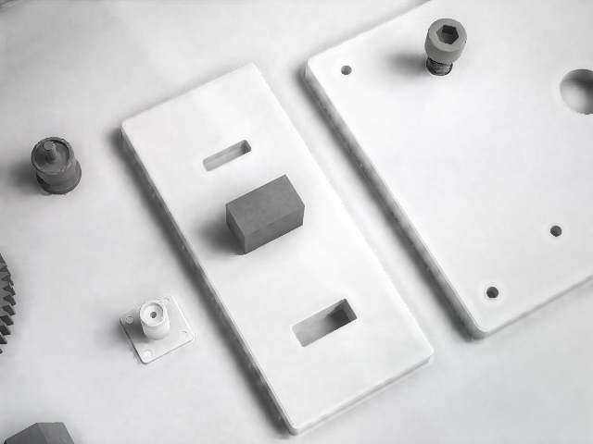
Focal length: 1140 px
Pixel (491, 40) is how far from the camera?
391mm
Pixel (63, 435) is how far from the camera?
327mm
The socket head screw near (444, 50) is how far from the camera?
367mm
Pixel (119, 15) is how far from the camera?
399mm
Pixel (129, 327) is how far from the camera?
354mm
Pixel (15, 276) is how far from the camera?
361mm
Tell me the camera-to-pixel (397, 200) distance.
367mm
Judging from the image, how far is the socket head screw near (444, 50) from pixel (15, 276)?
155mm
